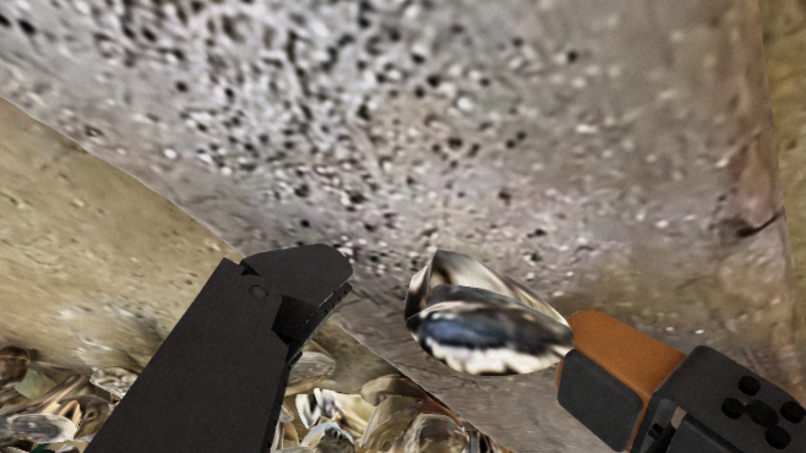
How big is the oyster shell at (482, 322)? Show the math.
True span ≈ 4.6 cm
Opposite edges: (410, 285), (558, 362)
Apparent span = √((558 - 410)² + (362 - 285)²) = 167 px
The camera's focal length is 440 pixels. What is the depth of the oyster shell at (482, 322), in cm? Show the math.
Depth = focal length × true span / apparent span = 440 × 4.6 / 167 = 12.1 cm
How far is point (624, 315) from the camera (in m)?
0.139
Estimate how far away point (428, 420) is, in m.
0.228
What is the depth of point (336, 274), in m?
0.109
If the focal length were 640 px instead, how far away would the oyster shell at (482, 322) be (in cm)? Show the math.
Depth = focal length × true span / apparent span = 640 × 4.6 / 167 = 17.6 cm
